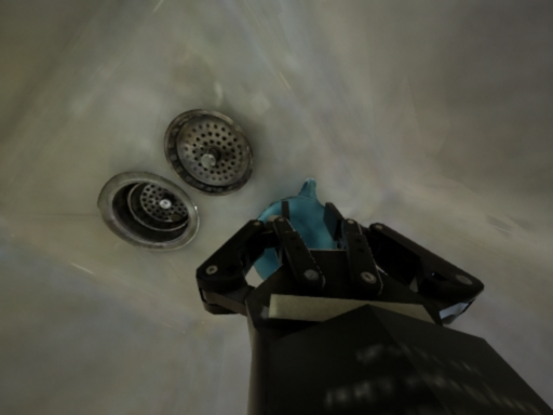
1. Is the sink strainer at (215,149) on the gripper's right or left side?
It's left for the sink strainer at (215,149).
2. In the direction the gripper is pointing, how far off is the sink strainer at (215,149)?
The sink strainer at (215,149): 2.1 centimeters.
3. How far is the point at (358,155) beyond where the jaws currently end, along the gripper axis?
Approximately 4.8 centimeters.
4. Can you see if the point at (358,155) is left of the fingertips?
No
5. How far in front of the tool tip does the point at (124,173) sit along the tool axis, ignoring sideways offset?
2.4 centimeters along the approach axis.
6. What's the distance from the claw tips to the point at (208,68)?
Something like 16.5 centimeters.
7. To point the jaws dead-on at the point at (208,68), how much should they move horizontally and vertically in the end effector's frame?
Shift 9.7 centimeters to the left and 12.9 centimeters up.
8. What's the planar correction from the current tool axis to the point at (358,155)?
The sideways and vertical offset from the gripper's axis to the point at (358,155) is 6.4 centimeters to the right and 5.0 centimeters up.
